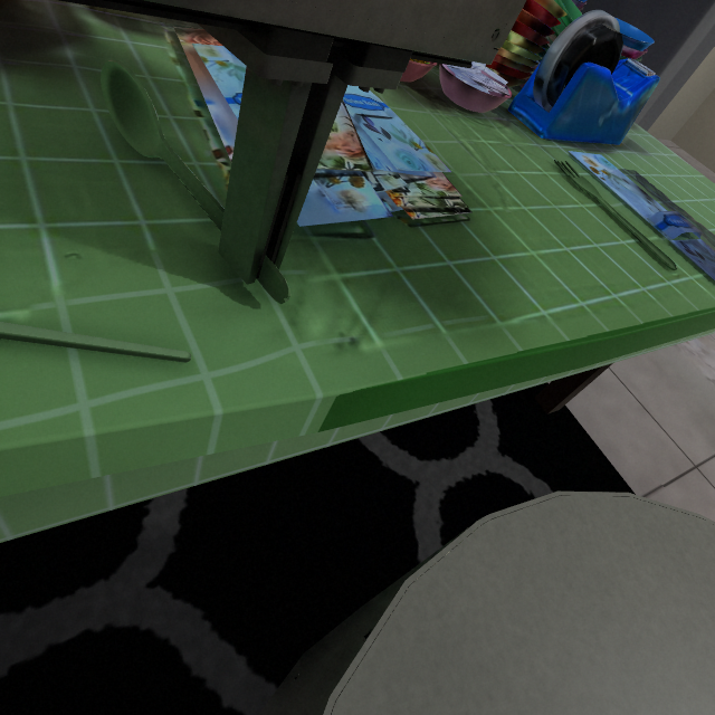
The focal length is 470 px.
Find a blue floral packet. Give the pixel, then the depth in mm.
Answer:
(667, 226), 434 mm

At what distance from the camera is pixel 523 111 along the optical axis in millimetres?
512

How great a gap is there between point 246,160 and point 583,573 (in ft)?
0.96

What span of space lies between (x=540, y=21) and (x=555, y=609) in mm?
554

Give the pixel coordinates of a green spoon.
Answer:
(122, 87)

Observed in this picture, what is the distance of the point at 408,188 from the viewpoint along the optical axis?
1.034 ft

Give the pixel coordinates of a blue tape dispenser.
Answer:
(560, 104)

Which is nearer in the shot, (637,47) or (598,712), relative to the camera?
(598,712)

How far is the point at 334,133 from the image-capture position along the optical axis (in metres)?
0.31

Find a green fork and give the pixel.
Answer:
(587, 188)

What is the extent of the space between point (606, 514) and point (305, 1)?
13.26 inches

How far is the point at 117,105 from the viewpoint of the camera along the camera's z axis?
251 millimetres

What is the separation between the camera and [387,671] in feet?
0.72

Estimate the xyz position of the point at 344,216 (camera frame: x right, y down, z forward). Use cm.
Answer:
(-0.7, -7.9, 26.4)

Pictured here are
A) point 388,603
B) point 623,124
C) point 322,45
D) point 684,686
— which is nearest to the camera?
point 322,45

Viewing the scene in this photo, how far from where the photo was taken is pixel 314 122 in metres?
0.17

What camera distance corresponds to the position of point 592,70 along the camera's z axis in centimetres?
47.2

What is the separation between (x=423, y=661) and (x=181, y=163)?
10.40 inches

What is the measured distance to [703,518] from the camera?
1.154 feet

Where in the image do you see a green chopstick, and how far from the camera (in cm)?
[156, 353], 17.5 cm

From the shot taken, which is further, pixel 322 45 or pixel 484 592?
pixel 484 592

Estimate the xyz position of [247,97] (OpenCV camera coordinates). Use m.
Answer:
(-0.038, -0.090, 0.164)
